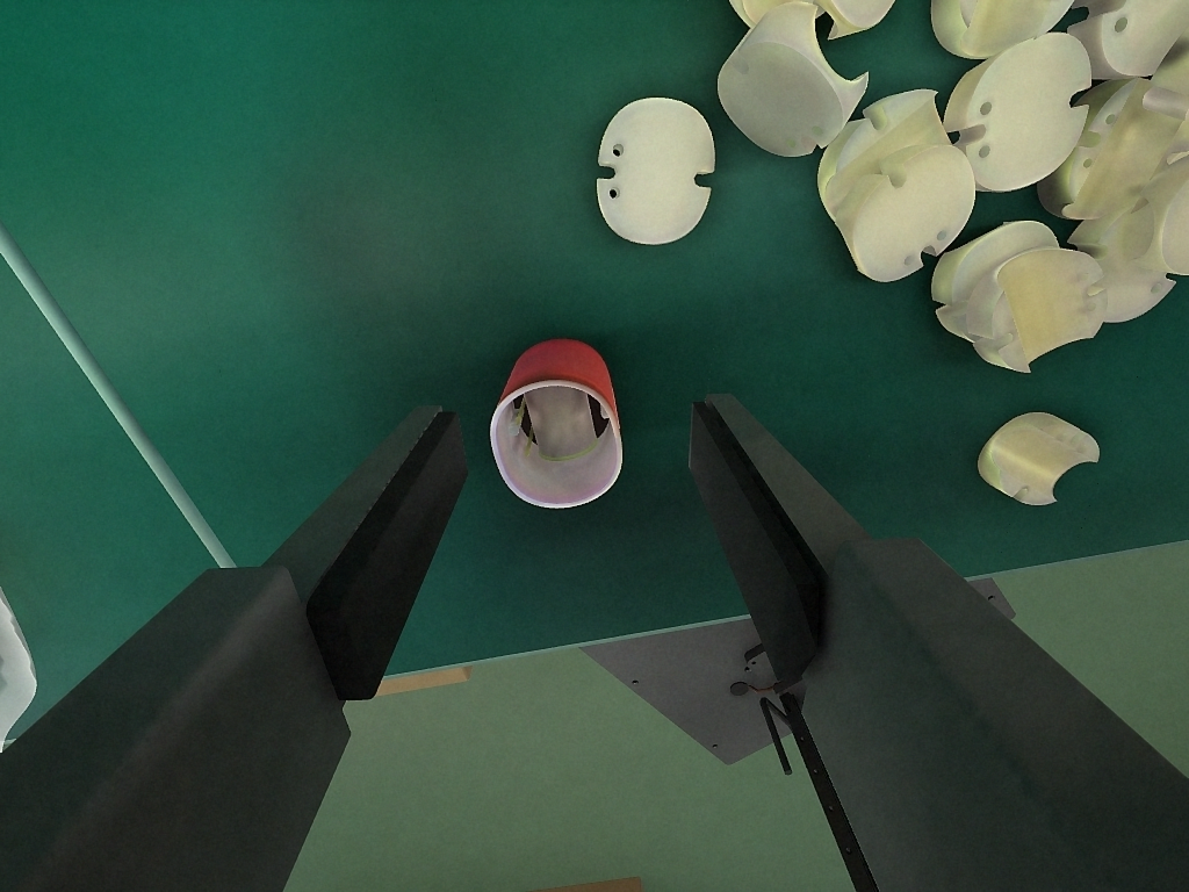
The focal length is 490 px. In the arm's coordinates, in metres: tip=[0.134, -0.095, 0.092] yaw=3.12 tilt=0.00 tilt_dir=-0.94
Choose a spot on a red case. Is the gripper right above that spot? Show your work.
Red case: pixel (538, 432)
Where the gripper would land: (577, 372)
Error right in the picture ≈ -0.011 m
Error up in the picture ≈ -0.015 m
Picture right, in the arm's axes = (cos(yaw), sin(yaw)) = (cos(3.12), sin(3.12)) = (-1.000, 0.022)
Picture up, in the arm's axes = (-sin(yaw), cos(yaw)) = (-0.022, -1.000)
Move = error right × picture right + error up × picture up = -0.011 × (-1.000, 0.022) + (-0.015) × (-0.022, -1.000) = (0.011, 0.015) m
Goal = tip + move = (0.134, -0.095) + (0.011, 0.015) = (0.145, -0.080) m
Distance to move = √(0.011² + 0.015²) = 0.019 m
Lined up (within 0.02 m)? 0.019 < 0.02, so yes
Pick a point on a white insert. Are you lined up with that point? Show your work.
White insert: pixel (669, 131)
Where the gripper would land: (577, 372)
Error right in the picture ≈ 0.022 m
Error up in the picture ≈ 0.049 m
Picture right, in the arm's axes = (cos(yaw), sin(yaw)) = (cos(3.12), sin(3.12)) = (-1.000, 0.022)
Picture up, in the arm's axes = (-sin(yaw), cos(yaw)) = (-0.022, -1.000)
Move = error right × picture right + error up × picture up = 0.022 × (-1.000, 0.022) + 0.049 × (-0.022, -1.000) = (-0.023, -0.049) m
Goal = tip + move = (0.134, -0.095) + (-0.023, -0.049) = (0.111, -0.144) m
Distance to move = √((-0.023)² + (-0.049)²) = 0.054 m
Lined up (within 0.02 m)? 0.054 ≥ 0.02, so no
